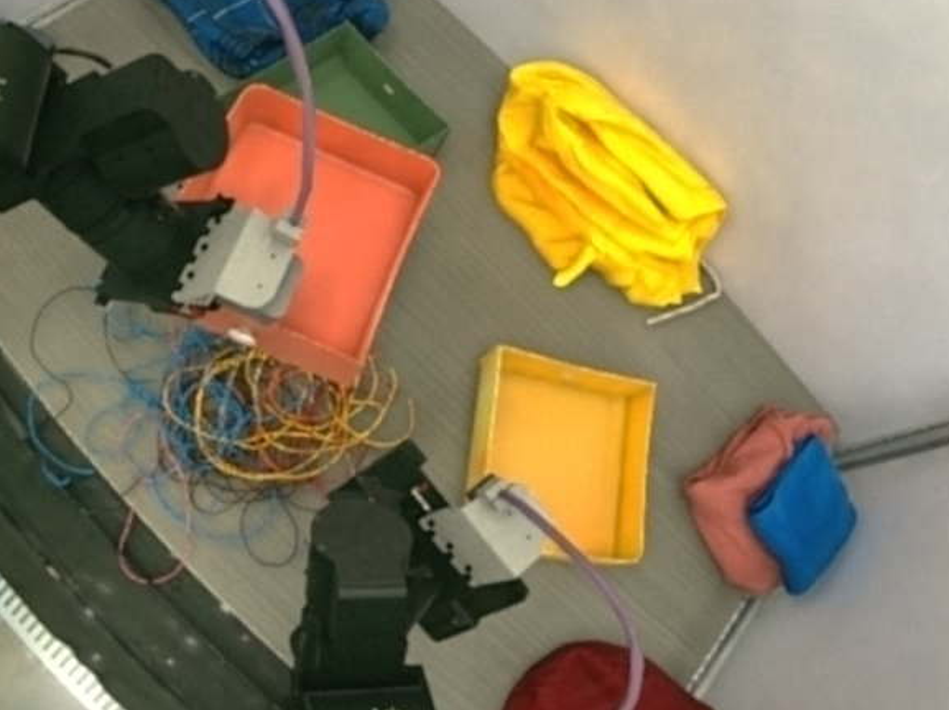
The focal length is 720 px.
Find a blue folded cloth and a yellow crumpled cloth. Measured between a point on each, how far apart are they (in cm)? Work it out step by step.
Blue folded cloth: pixel (790, 507), depth ≈ 79.9 cm
Yellow crumpled cloth: pixel (553, 188), depth ≈ 83.2 cm
Difference across the image ≈ 46.4 cm
Depth difference = 83.2 - 79.9 = 3.3 cm
Total distance = sqrt(difference across the image^2 + depth difference^2) = sqrt(46.4^2 + 3.3^2) = 46.5 cm
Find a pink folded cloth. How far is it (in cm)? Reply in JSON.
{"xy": [767, 433], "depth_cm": 86.6}
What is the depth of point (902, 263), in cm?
75.6
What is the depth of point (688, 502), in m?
0.839
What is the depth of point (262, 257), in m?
0.387
